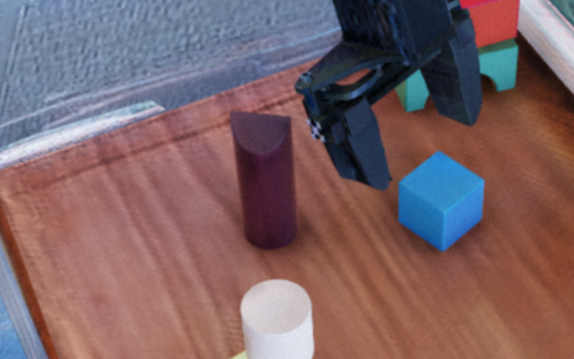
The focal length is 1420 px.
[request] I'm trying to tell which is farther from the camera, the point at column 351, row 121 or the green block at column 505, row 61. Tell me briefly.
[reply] The more distant is the green block at column 505, row 61.
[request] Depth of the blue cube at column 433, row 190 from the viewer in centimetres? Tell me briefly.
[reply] It's roughly 66.2 cm from the lens.
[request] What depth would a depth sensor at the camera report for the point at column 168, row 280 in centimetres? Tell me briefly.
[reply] That's 67.1 cm.
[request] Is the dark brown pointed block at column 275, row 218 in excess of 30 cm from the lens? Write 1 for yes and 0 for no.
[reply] 1
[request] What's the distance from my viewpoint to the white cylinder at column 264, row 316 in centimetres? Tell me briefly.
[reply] It's about 57.7 cm away.
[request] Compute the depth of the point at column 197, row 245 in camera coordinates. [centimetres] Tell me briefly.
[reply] Maybe 68.5 cm.
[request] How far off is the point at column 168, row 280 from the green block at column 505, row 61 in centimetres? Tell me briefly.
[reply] About 20.9 cm, straight-line.
